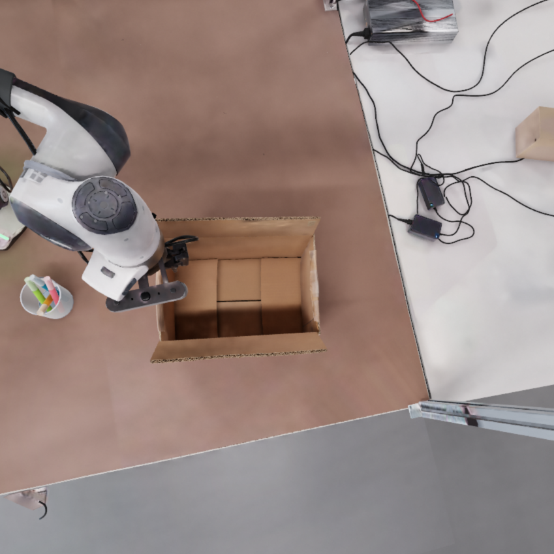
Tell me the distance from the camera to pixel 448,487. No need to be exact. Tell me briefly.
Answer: Looking through the camera, pixel 448,487 is about 6 ft away.
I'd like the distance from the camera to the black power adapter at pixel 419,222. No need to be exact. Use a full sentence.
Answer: Looking through the camera, the black power adapter at pixel 419,222 is about 4 ft away.
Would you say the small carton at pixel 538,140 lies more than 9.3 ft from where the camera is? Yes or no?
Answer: no
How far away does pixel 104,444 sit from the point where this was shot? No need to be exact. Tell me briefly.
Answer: The depth at pixel 104,444 is 4 ft.
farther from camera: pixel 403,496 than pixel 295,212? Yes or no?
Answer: yes
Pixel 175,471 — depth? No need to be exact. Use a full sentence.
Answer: Relative to the camera, pixel 175,471 sits at a depth of 6 ft.
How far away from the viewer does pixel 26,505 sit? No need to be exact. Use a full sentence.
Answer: The distance from the camera to pixel 26,505 comes out to 4 ft.
